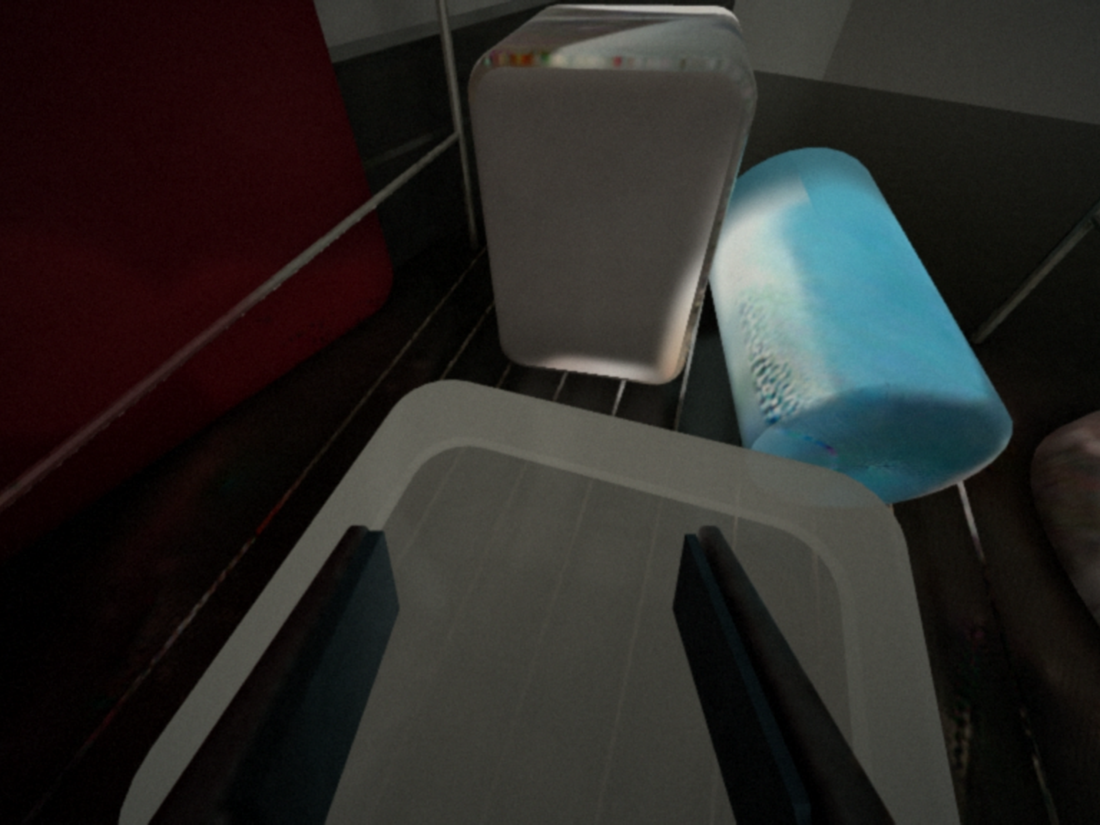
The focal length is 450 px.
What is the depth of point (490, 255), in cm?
18.7
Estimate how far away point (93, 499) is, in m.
0.197
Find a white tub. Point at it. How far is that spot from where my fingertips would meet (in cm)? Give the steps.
Where the fingertips would meet: pixel (534, 572), depth ≈ 9.1 cm
White tub: pixel (618, 168), depth ≈ 15.1 cm
Forward = object depth − fingertip depth = 15.1 − 9.1 = 6.0 cm
Right of the fingertips ≈ 2.6 cm
Down from the fingertips ≈ -11.3 cm
Total distance = √(forward² + right² + down²) = √(6.0² + 2.6² + (-11.3)²) = 13.1 cm
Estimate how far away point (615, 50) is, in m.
0.131
